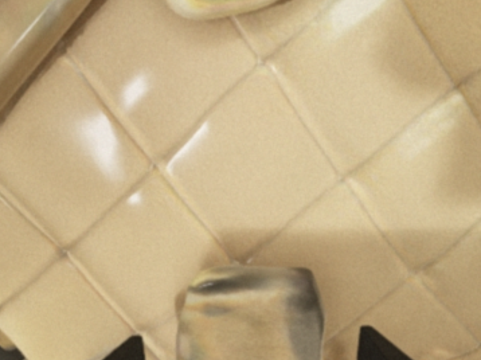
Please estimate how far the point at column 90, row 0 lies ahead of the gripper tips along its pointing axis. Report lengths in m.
Roughly 0.029 m ahead of the tips.
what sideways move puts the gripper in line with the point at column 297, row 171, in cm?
It comes to 1.4 cm to the right.
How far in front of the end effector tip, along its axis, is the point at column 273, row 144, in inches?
Still 0.9 in.
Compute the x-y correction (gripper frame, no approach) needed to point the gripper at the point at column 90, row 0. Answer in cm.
It's 4.5 cm to the left and 9.6 cm up in the gripper's frame.
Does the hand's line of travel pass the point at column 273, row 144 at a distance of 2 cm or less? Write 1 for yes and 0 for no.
0
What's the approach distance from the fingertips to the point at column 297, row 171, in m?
The point at column 297, row 171 is 0.022 m ahead.
